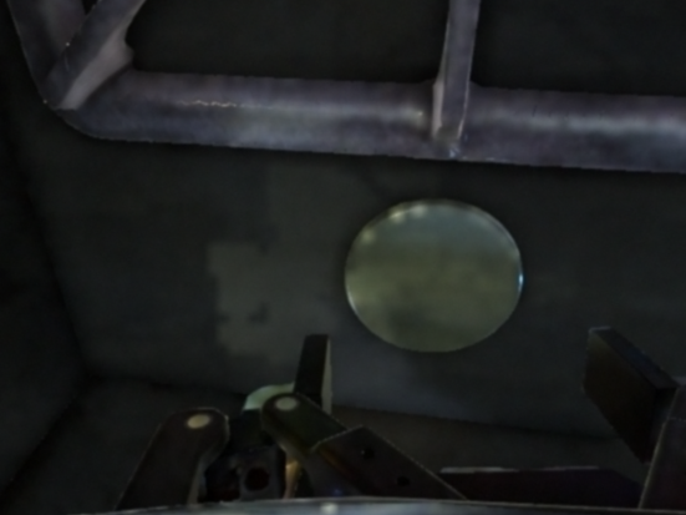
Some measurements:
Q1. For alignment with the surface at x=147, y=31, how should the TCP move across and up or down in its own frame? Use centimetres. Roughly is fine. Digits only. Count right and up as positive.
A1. [-10, 10]

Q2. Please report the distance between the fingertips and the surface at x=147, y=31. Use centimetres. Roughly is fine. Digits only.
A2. 14

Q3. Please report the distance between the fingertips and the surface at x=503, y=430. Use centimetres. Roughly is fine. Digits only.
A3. 9

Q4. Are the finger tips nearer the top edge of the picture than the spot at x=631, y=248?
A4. no

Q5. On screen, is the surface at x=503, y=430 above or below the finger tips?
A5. below

